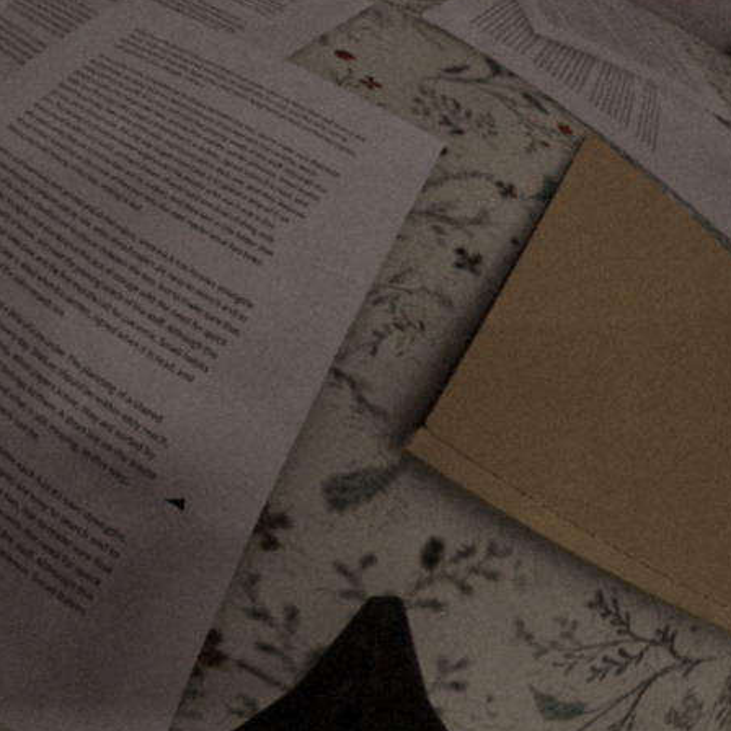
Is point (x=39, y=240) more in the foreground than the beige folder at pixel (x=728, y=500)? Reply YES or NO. YES.
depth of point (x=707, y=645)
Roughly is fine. 16 cm.
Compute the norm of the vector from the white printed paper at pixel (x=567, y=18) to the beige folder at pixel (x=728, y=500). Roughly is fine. 41 cm.
